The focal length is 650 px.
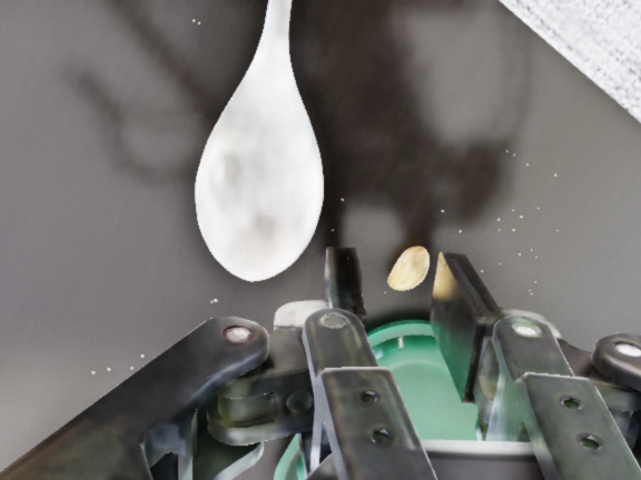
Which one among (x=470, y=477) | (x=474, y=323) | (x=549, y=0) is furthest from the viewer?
(x=549, y=0)

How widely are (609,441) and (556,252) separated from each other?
0.11 meters

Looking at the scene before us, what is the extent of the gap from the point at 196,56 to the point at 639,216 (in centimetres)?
13.3

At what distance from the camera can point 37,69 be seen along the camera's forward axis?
0.554ft

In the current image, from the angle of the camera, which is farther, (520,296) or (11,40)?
(520,296)

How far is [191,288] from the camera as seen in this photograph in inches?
7.62

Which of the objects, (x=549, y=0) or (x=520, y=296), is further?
(x=520, y=296)

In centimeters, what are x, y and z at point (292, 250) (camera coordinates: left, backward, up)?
(0.8, -17.6, -0.3)

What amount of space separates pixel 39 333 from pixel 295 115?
105 millimetres

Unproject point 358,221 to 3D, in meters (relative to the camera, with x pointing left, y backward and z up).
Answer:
(-0.011, -0.186, 0.005)

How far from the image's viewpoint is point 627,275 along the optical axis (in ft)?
0.64

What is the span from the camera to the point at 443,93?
0.17 m

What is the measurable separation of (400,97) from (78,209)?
0.10 metres

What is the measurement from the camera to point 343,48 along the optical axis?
0.551 ft

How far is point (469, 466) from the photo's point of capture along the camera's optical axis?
0.09 m

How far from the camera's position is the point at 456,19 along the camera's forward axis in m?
0.17

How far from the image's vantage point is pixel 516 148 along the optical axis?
179mm
